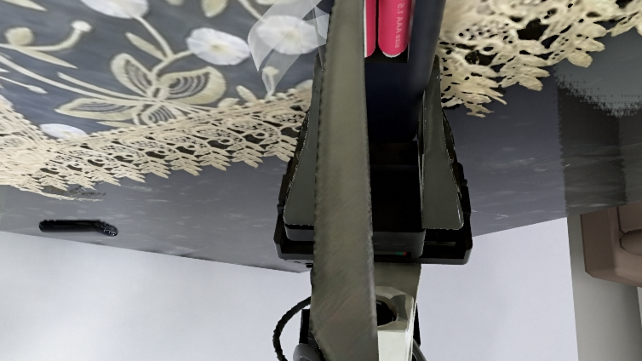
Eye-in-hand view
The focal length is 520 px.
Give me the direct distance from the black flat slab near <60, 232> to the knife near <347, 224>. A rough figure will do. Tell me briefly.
57 cm or so.
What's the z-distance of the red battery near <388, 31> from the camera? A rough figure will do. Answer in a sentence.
The camera is 17 cm from the red battery near <388, 31>.
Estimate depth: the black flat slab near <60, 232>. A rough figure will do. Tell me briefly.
Around 60 cm.
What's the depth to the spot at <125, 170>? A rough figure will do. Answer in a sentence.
I'd estimate 39 cm.
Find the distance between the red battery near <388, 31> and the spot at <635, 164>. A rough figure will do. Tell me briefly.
Around 24 cm.
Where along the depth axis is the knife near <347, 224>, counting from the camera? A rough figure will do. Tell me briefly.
Close to 11 cm.
